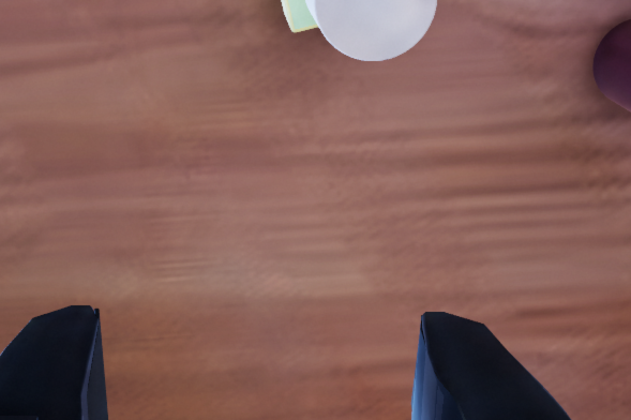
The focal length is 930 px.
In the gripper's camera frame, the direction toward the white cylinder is up.
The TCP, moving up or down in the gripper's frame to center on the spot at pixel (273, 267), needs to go 1.7 inches down.
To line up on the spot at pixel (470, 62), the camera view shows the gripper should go up.
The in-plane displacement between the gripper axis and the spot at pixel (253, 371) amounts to 0.0 inches to the left and 3.2 inches down.
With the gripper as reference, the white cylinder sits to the right.
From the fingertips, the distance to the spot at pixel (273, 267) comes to 5.6 inches.
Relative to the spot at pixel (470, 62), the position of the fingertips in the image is lower.
